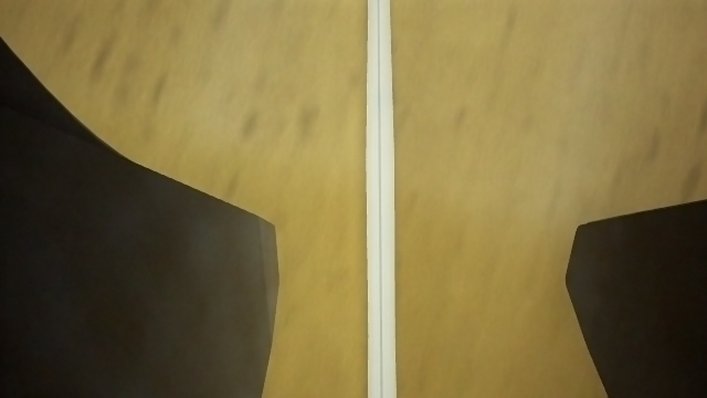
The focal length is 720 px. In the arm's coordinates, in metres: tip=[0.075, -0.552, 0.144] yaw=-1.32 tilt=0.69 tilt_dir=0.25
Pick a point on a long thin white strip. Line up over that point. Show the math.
Long thin white strip: at (377, 40)
Going straight down, the gripper lands at: (400, 247)
Offset right in the picture ≈ -0.006 m
Offset up in the picture ≈ 0.047 m
Picture right, in the arm's axes = (cos(yaw), sin(yaw)) = (cos(-1.32), sin(-1.32)) = (0.248, -0.969)
Picture up, in the arm's axes = (-sin(yaw), cos(yaw)) = (0.969, 0.248)
Move = offset right * picture right + offset up * picture up = -0.006 * (0.248, -0.969) + 0.047 * (0.969, 0.248) = (0.044, 0.017) m
Goal = tip + move = (0.075, -0.552) + (0.044, 0.017) = (0.119, -0.535) m
Length of the move = sqrt(0.044^2 + 0.017^2) = 0.047 m
Lined up already (within 0.02 m)? 0.047 >= 0.02, so no
